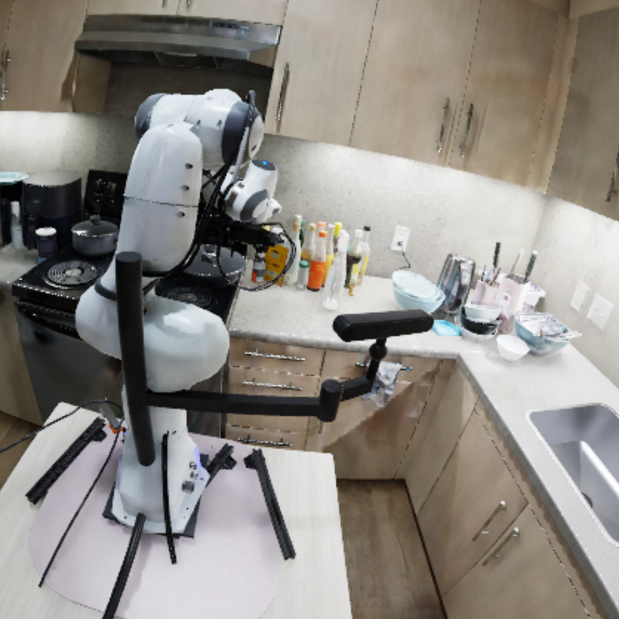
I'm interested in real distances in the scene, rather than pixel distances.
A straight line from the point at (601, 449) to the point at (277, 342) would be 117.9 cm long.
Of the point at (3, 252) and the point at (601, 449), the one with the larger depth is the point at (3, 252).
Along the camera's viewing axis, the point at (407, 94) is 116.0 cm out.
